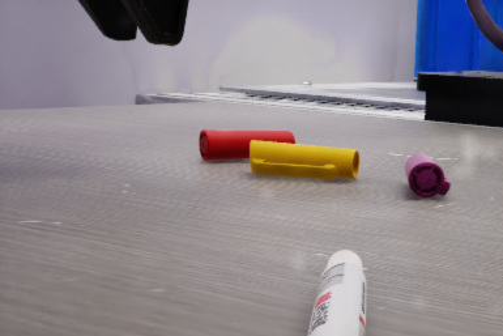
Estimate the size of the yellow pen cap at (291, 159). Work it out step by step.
Physical span ≈ 4.0 cm
Opposite edges: (249, 156), (359, 165)
Span in the image = √((359 - 249)² + (165 - 156)²) = 110 px
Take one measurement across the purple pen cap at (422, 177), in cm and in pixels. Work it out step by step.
Physical span ≈ 1.2 cm
Opposite edges: (410, 185), (441, 167)
Span in the image = √((441 - 410)² + (185 - 167)²) = 36 px
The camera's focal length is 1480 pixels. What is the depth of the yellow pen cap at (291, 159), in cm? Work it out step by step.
Distance = focal length × physical span / span in the image = 1480 × 4.0 / 110 = 53.8 cm
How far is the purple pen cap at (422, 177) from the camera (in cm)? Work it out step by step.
Distance = focal length × physical span / span in the image = 1480 × 1.2 / 36 = 49.3 cm
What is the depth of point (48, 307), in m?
0.306
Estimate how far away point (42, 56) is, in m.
0.910
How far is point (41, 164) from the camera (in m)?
0.561
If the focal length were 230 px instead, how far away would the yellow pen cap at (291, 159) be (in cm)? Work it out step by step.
Distance = focal length × physical span / span in the image = 230 × 4.0 / 110 = 8.4 cm
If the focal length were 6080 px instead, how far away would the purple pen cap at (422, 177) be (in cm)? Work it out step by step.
Distance = focal length × physical span / span in the image = 6080 × 1.2 / 36 = 202.7 cm
